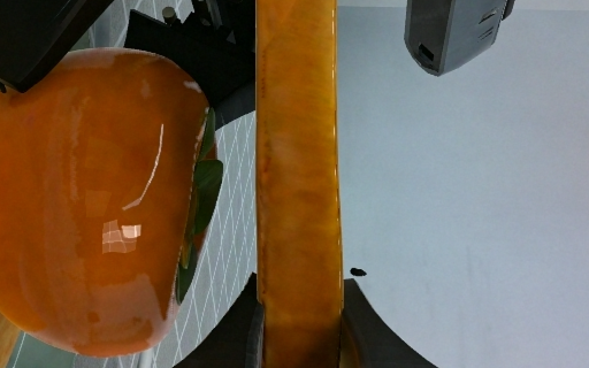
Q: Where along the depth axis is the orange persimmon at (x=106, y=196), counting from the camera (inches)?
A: The distance between the lens and the orange persimmon at (x=106, y=196) is 7.5 inches.
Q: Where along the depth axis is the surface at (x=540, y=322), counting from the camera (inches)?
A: The distance between the lens and the surface at (x=540, y=322) is 38.6 inches.
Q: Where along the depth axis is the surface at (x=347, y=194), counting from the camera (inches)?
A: The distance between the lens and the surface at (x=347, y=194) is 45.4 inches.
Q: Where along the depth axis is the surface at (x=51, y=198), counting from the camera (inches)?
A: The distance between the lens and the surface at (x=51, y=198) is 7.4 inches.
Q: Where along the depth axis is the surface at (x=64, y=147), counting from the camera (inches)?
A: The distance between the lens and the surface at (x=64, y=147) is 7.5 inches.
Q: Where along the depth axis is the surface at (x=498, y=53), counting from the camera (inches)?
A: The distance between the lens and the surface at (x=498, y=53) is 55.1 inches.
